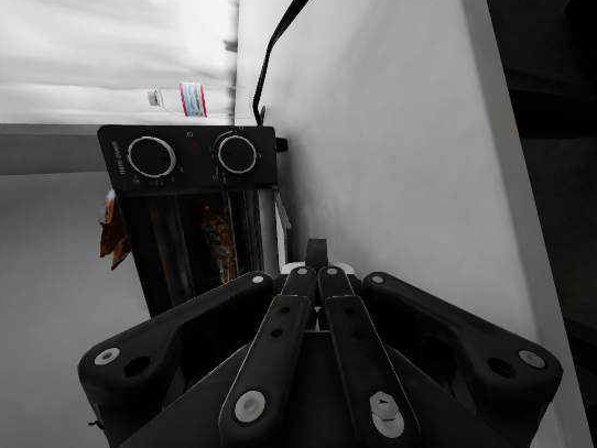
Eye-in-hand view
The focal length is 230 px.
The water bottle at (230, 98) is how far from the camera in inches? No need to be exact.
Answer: About 19 in
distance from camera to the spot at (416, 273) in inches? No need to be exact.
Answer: About 5 in
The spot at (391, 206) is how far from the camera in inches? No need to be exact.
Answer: About 5 in
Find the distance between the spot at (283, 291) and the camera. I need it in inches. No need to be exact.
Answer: About 3 in
